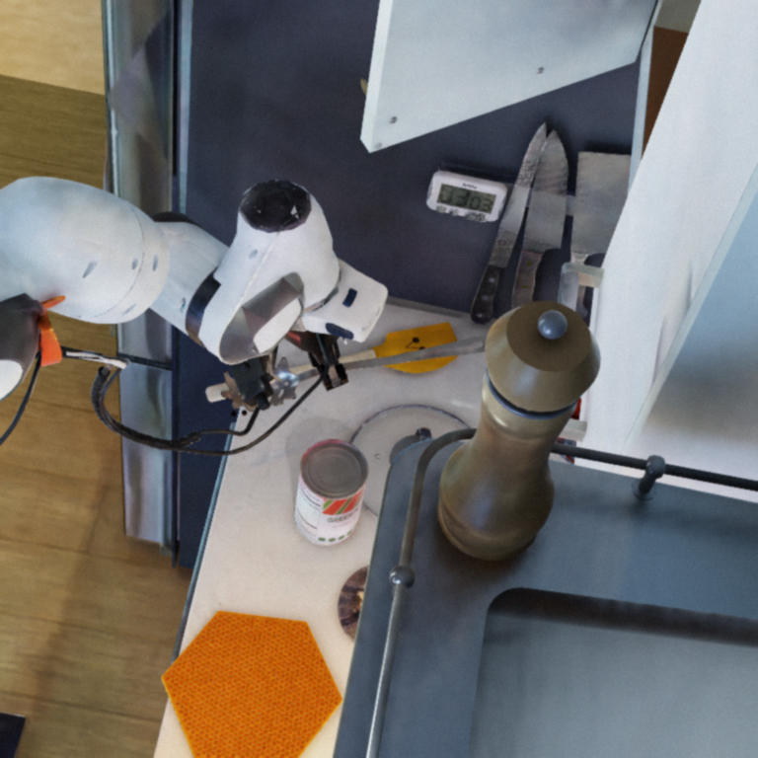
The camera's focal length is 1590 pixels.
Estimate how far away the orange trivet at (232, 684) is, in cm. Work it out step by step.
True size ≈ 18.5 cm
Opposite edges: (164, 684), (336, 684)
Apparent size = 336 - 164 = 172 px
Depth = focal length · true size / apparent size = 1590 · 18.5 / 172 = 171.0 cm
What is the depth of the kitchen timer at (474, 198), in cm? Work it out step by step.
True size ≈ 8.6 cm
Opposite edges: (428, 188), (503, 205)
Apparent size = √((503 - 428)² + (205 - 188)²) = 77 px
Depth = focal length · true size / apparent size = 1590 · 8.6 / 77 = 177.6 cm
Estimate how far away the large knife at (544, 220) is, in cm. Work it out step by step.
True size ≈ 4.2 cm
Opposite edges: (527, 217), (563, 224)
Apparent size = √((563 - 527)² + (224 - 217)²) = 37 px
Depth = focal length · true size / apparent size = 1590 · 4.2 / 37 = 180.5 cm
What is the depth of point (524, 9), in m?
1.416
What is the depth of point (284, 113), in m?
1.768
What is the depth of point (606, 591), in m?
0.913
